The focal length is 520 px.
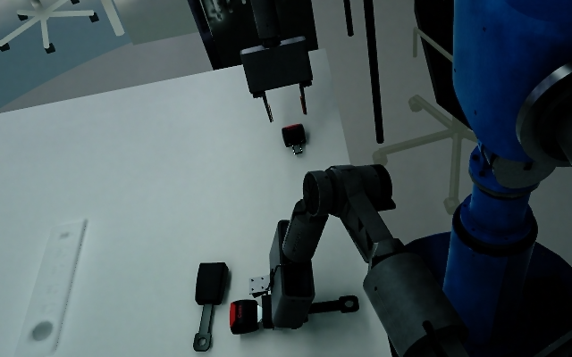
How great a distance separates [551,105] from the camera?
0.583m

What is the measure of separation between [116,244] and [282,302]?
49.3cm

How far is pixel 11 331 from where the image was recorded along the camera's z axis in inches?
38.38

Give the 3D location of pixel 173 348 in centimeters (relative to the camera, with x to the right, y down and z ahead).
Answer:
(-19.2, 29.1, 89.6)

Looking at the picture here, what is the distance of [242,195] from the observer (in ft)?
3.630

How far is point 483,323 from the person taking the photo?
119.6 cm

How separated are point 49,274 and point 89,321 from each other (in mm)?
161

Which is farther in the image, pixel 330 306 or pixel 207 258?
pixel 207 258

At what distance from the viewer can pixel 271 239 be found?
101.6 centimetres

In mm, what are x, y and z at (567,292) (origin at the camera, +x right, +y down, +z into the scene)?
(689, 279, 1286)

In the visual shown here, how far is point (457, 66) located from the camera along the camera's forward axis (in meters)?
0.821

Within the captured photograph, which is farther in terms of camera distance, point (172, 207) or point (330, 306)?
point (172, 207)

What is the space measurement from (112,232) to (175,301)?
0.240 meters

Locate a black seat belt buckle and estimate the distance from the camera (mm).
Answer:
(325, 309), 865 mm

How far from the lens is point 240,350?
874mm

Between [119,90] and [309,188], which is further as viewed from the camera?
[119,90]

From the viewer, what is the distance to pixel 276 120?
124.9 centimetres

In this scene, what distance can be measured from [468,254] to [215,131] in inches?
24.87
